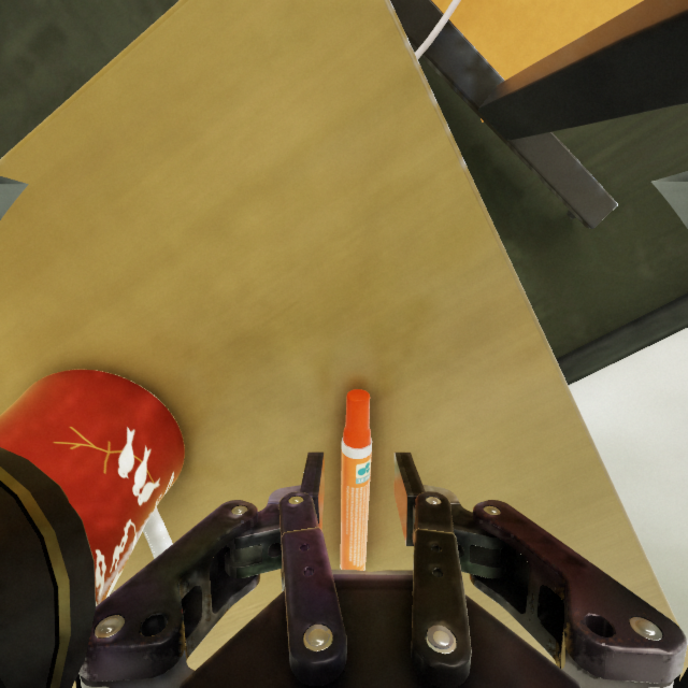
Need depth of the orange marker located at (x=352, y=544) from the camera.
a: 24 cm b: 37 cm
a
Q: distance between the orange marker located at (x=352, y=544) and the spot at pixel (x=588, y=187)?
a: 172 cm b: 121 cm c: 85 cm d: 245 cm
c
How much depth separates the spot at pixel (x=588, y=187) from the spot at pixel (x=586, y=281)?
a: 22 cm b: 16 cm
b
What's farther from the viewpoint: the spot at pixel (x=544, y=285) or the spot at pixel (x=373, y=22)?
a: the spot at pixel (x=544, y=285) b: the spot at pixel (x=373, y=22)
a
Has the spot at pixel (x=110, y=450) got more than 9.8 cm of space between it and the camera?
a: Yes b: No
a
Tell me how far into the scene the spot at pixel (x=507, y=228) sits, measured from the camera.
a: 90 cm b: 190 cm
a
Please give distance of the spot at pixel (x=544, y=285) from the spot at pixel (x=507, y=228).
a: 25 cm b: 12 cm c: 17 cm
c
